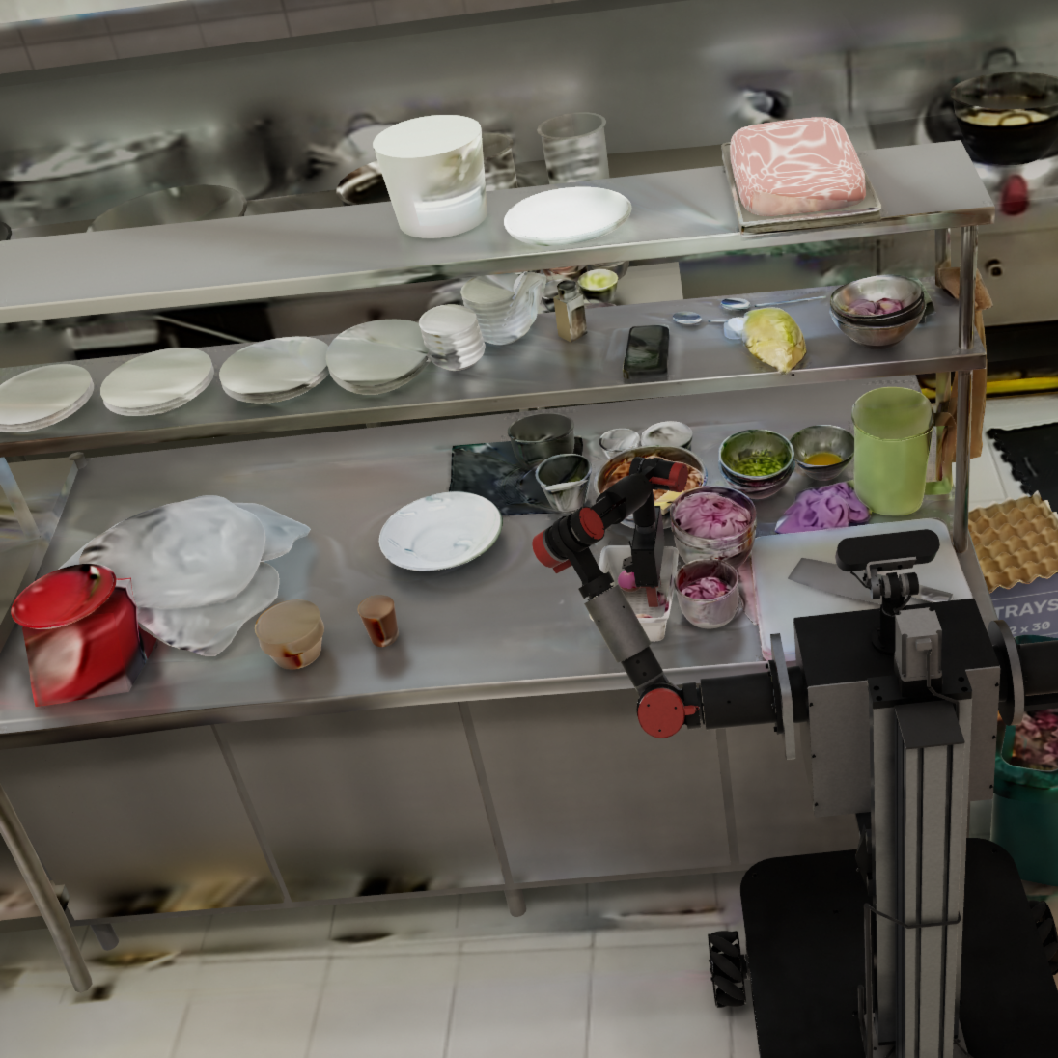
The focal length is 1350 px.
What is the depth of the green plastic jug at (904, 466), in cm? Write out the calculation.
Real size ≈ 26.3 cm
Opposite edges: (904, 388), (904, 515)
Size in pixels = 515 - 388 = 127 px
Distance from the camera = focal length × real size / size in pixels = 1350 × 26.3 / 127 = 279.6 cm
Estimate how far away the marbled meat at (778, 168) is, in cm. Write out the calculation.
Real size ≈ 21.5 cm
Opposite edges: (733, 174), (857, 158)
Size in pixels = √((857 - 733)² + (174 - 158)²) = 125 px
Distance from the camera = focal length × real size / size in pixels = 1350 × 21.5 / 125 = 232.2 cm
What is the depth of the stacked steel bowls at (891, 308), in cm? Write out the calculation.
Real size ≈ 16.9 cm
Opposite edges: (835, 323), (925, 300)
Size in pixels = √((925 - 835)² + (323 - 300)²) = 93 px
Distance from the camera = focal length × real size / size in pixels = 1350 × 16.9 / 93 = 245.3 cm
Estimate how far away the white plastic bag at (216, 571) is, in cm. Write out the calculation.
Real size ≈ 32.5 cm
Opposite edges: (137, 514), (266, 607)
Size in pixels = √((266 - 137)² + (607 - 514)²) = 159 px
Distance from the camera = focal length × real size / size in pixels = 1350 × 32.5 / 159 = 275.9 cm
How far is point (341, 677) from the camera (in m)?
2.59
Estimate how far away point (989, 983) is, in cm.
249.1
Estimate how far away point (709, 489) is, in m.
2.76
